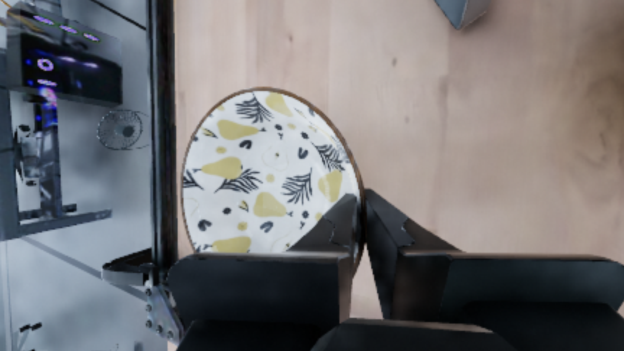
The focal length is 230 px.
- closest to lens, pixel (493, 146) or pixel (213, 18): pixel (493, 146)
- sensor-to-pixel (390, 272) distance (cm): 6
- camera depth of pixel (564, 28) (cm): 12
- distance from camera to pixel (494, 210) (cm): 14
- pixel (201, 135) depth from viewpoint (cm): 14
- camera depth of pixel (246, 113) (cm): 13
